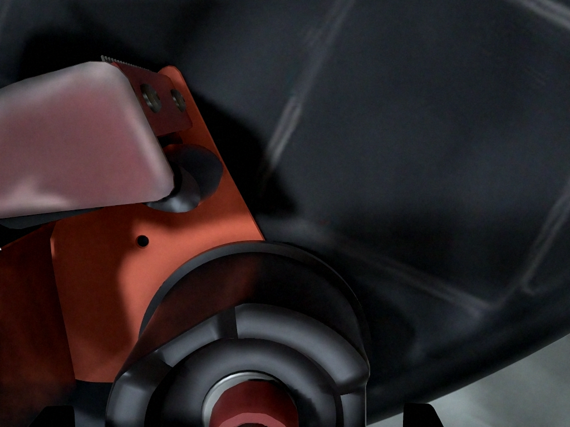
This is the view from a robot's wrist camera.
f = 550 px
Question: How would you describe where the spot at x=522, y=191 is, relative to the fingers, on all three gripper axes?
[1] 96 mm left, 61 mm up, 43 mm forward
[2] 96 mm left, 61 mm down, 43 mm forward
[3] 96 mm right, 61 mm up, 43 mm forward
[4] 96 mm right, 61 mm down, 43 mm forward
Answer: [3]

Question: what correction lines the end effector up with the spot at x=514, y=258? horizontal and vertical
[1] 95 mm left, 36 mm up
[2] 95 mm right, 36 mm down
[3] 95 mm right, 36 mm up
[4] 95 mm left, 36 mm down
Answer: [3]

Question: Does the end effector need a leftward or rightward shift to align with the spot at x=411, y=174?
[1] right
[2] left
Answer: [1]

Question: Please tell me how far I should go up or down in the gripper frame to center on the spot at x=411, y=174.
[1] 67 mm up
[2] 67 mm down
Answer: [1]

